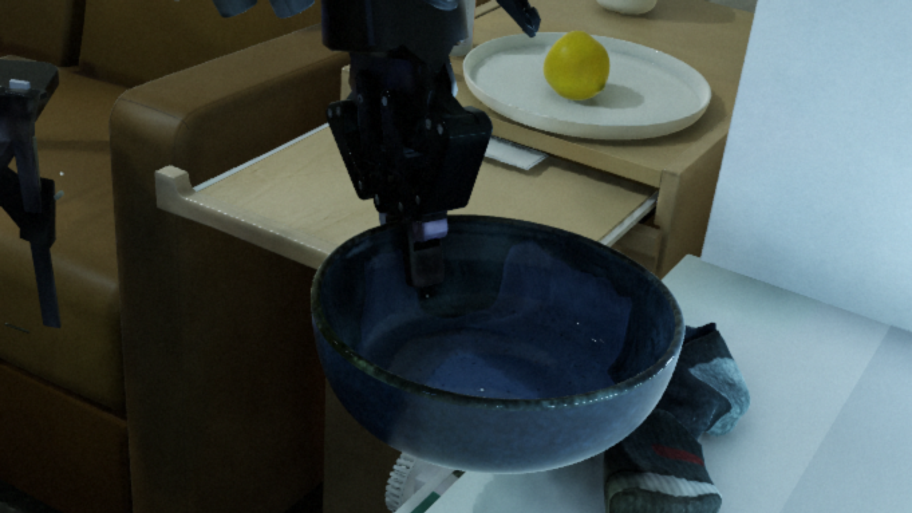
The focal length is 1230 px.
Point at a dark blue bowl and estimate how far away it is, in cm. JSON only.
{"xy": [486, 343], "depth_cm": 67.3}
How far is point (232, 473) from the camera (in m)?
1.54
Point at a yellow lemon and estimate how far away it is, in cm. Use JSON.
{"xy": [577, 56], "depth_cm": 124.9}
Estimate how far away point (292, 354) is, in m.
1.57
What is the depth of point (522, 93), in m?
1.28
